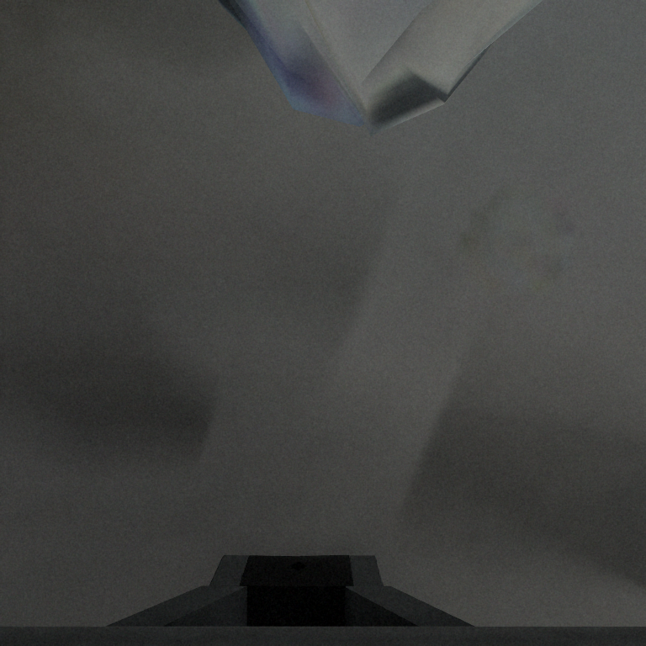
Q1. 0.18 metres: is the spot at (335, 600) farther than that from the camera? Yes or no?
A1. No.

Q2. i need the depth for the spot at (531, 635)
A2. About 6.3 centimetres from the camera.

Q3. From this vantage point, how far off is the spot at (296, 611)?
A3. Estimated at 9.8 centimetres.

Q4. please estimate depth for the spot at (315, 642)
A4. 6.1 centimetres, roughly.

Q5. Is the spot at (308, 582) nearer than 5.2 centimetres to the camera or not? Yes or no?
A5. No.

